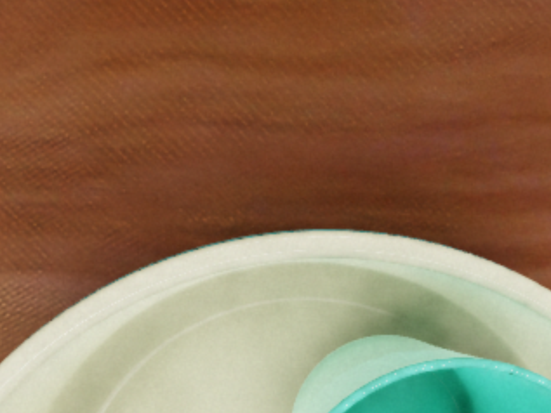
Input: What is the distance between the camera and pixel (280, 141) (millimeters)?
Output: 163 millimeters.
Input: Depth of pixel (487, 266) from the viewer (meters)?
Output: 0.103 meters.
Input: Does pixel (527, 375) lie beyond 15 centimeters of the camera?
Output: No.
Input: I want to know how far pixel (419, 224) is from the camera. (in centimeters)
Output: 16.3 centimeters.
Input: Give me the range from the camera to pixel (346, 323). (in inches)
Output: 6.2 inches.
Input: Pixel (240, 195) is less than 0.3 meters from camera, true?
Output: Yes.
